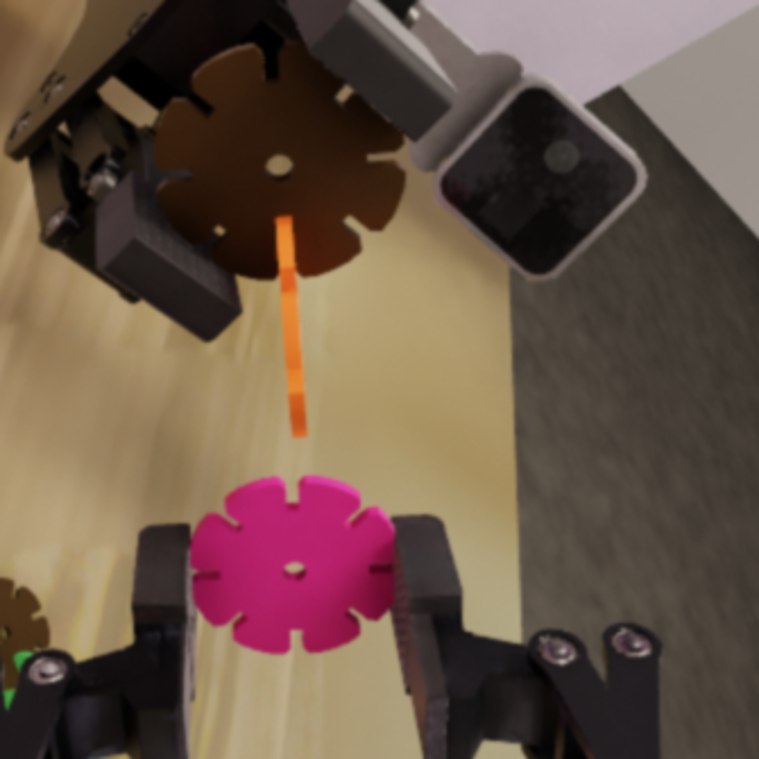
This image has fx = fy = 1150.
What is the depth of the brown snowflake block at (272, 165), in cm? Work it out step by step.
Physical size ≈ 2.8 cm
Edge pixels: (211, 109), (362, 249)
Apparent size = √((362 - 211)² + (249 - 109)²) = 206 px
Distance from the camera = focal length · physical size / apparent size = 1150 · 2.8 / 206 = 15.6 cm
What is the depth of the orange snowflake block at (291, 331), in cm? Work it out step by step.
Physical size ≈ 3.0 cm
Edge pixels: (283, 217), (299, 437)
Apparent size = √((299 - 283)² + (437 - 217)²) = 221 px
Distance from the camera = focal length · physical size / apparent size = 1150 · 3.0 / 221 = 15.6 cm
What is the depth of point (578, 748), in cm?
14.4
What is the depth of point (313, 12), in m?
0.14
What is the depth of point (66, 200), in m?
0.17
